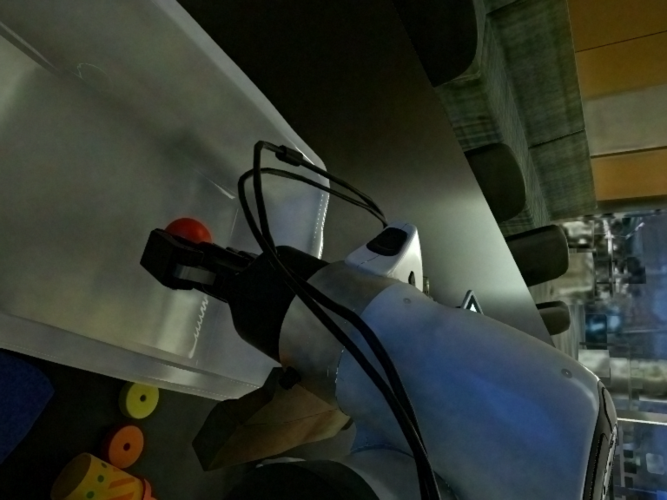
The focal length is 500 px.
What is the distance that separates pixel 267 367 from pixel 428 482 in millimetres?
316

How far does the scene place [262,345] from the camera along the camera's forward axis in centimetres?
32.8

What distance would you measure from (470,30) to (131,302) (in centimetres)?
105.6

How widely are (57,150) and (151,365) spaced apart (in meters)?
0.19

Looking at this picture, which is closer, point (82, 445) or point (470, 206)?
point (82, 445)

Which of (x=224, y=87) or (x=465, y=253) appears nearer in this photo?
(x=224, y=87)

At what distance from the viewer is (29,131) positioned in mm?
377

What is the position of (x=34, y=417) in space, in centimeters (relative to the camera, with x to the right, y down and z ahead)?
(-21.1, 11.8, 35.2)

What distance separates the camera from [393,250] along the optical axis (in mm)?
327

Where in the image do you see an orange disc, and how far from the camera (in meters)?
(119,440), 0.418 meters

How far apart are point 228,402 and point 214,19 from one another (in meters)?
0.44

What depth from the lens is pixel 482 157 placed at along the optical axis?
5.609 ft

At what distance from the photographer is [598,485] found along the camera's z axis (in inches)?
8.28

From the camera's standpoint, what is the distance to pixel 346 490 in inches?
7.80

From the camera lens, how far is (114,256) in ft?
1.42

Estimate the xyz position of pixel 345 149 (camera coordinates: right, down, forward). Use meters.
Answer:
(0.019, -0.162, 0.805)

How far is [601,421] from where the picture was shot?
21.6cm

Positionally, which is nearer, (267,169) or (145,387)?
(267,169)
